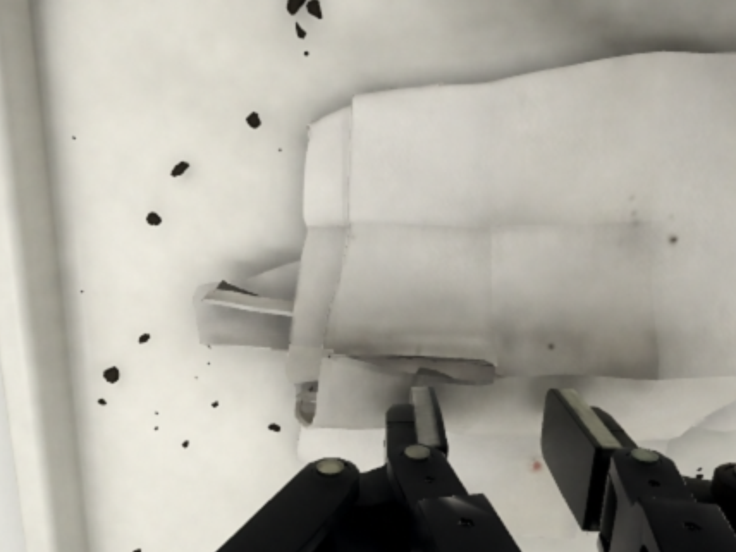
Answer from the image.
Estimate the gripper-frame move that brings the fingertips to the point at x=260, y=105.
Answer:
left by 7.2 centimetres, up by 8.8 centimetres, forward by 6.1 centimetres
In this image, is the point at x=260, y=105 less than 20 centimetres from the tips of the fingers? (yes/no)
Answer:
yes
